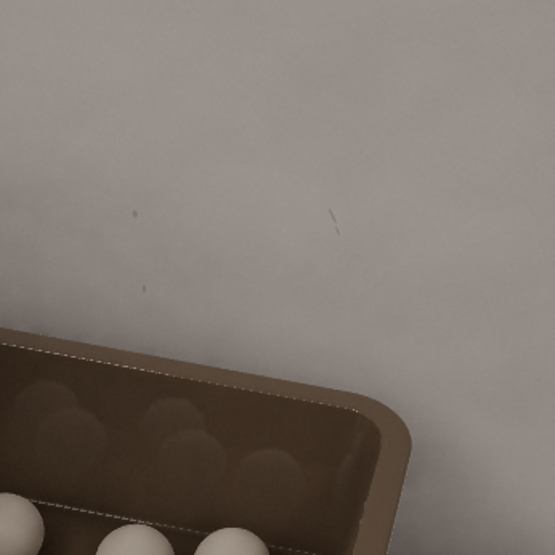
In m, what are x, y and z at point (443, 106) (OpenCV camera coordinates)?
(0.080, -0.083, 0.699)

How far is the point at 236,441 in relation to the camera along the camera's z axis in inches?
30.06

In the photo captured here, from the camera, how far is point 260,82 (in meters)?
0.714

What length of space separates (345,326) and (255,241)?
69 millimetres

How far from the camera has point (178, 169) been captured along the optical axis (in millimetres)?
753

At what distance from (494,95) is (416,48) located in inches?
1.72

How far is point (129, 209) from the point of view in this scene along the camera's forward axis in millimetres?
773

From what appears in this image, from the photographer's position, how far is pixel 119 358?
2.514 ft

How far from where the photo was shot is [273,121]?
724 millimetres

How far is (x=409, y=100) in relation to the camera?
701mm

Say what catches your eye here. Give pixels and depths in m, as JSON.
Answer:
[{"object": "white table tennis ball", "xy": [0, 530], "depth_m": 0.733}]

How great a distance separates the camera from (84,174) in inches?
30.21

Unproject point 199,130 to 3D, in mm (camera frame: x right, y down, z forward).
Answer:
(-39, -74, 737)

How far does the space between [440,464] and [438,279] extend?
0.419ft

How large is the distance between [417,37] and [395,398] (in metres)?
0.218
